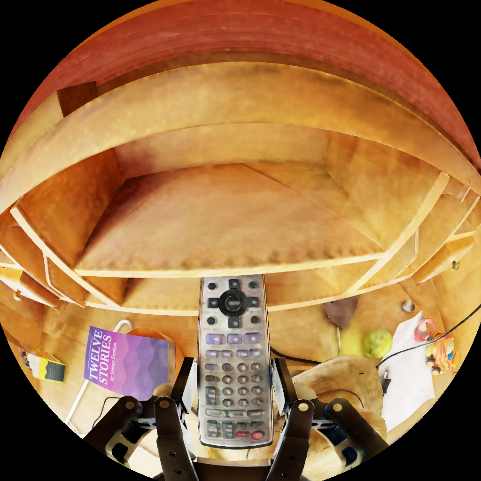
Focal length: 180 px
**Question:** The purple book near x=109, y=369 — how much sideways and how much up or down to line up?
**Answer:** Left: 20 centimetres, down: 12 centimetres

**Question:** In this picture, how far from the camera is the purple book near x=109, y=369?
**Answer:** About 17 centimetres

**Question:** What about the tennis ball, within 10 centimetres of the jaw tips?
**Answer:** Nope

